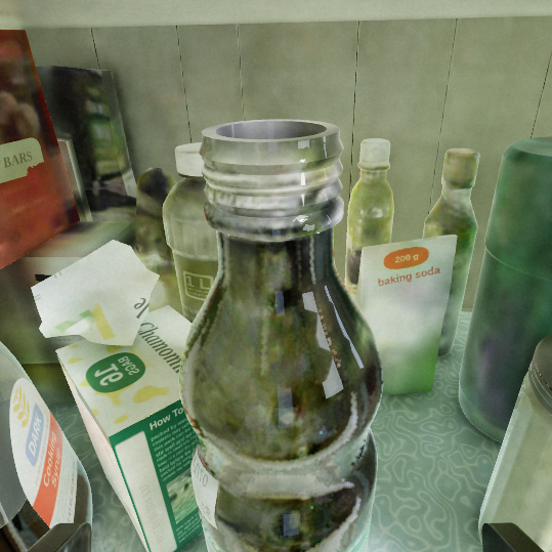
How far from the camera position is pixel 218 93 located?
378 millimetres

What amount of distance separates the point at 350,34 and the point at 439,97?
96mm

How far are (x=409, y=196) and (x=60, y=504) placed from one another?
36.0 cm

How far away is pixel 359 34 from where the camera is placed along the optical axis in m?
0.335

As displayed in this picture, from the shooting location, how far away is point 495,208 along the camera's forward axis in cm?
24.4

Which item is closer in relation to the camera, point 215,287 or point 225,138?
point 225,138

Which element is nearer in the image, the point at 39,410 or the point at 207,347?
the point at 207,347

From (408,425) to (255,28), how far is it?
353 millimetres

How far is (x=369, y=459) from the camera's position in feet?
0.440

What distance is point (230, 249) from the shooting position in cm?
9.7

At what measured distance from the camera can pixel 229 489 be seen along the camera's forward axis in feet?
0.404

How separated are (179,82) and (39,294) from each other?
0.818ft

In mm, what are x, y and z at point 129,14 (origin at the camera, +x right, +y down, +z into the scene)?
(-98, -175, 269)

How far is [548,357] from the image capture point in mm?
171

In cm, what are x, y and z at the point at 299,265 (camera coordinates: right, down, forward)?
(0.6, -0.3, 9.5)

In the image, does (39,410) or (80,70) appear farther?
(80,70)

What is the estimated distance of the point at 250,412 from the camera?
10.0 cm
